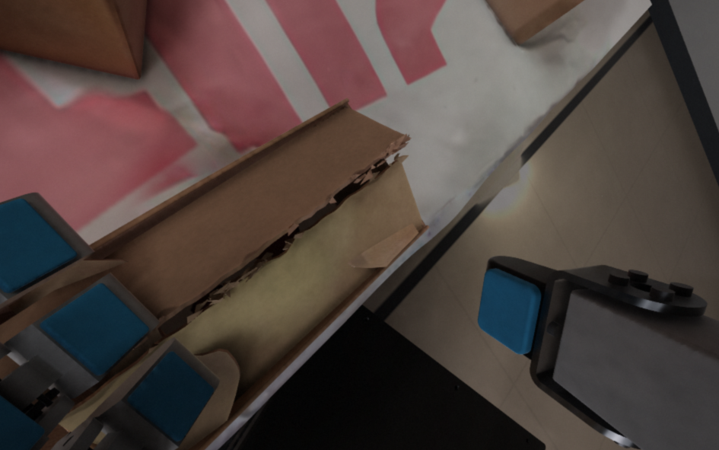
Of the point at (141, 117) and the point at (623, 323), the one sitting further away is the point at (141, 117).
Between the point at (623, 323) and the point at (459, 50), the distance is 50 cm.
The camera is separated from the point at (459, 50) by 47 cm.
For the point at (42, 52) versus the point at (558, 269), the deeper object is the point at (558, 269).
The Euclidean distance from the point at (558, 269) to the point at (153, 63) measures 150 cm.
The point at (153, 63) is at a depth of 28 cm.
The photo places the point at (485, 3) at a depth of 51 cm.
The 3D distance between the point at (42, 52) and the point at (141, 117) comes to 7 cm.
